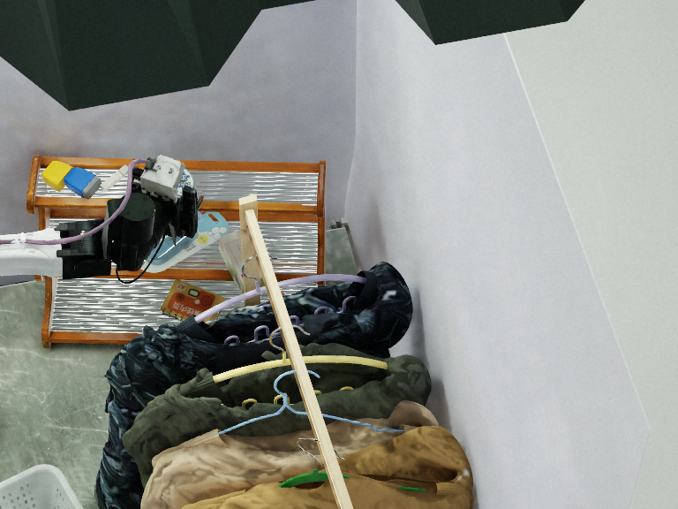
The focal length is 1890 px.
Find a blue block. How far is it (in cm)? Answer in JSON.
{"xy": [89, 185], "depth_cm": 308.4}
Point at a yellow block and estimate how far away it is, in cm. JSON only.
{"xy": [54, 175], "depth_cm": 309.6}
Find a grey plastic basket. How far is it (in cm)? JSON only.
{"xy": [45, 495], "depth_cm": 302.8}
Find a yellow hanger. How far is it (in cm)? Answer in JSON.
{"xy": [259, 367], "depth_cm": 267.1}
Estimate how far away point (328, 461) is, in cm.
244.3
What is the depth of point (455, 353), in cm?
263.0
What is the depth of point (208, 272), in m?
3.168
